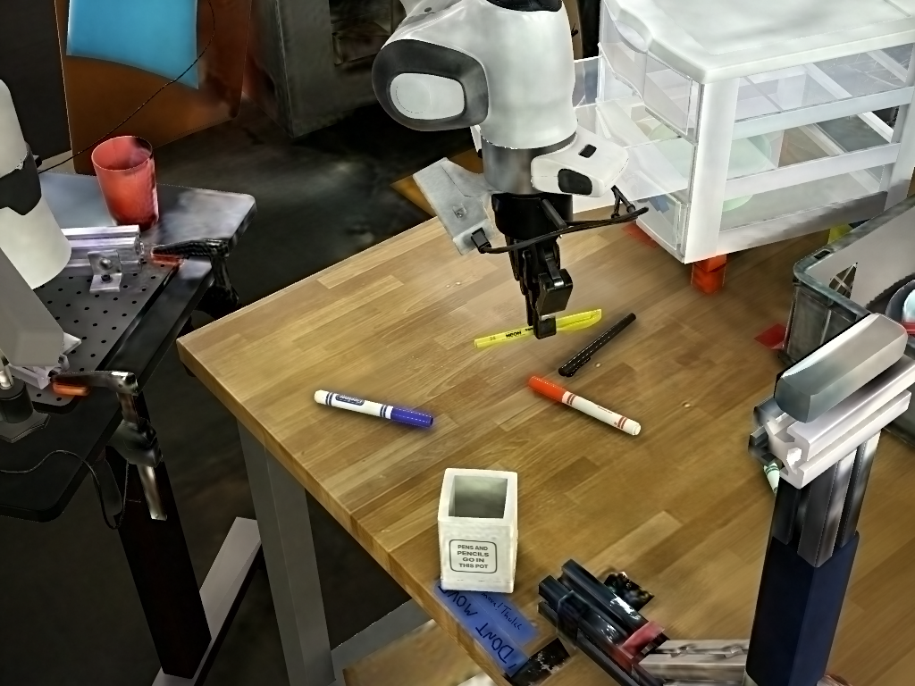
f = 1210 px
The physical width of the white pen holder @ 466,510 comes out to 8 cm.
The physical length of the white pen holder @ 466,510 comes to roughly 11 cm.
The direct distance between the red cup @ 126,191 and the red block @ 709,273 works out to 75 cm.
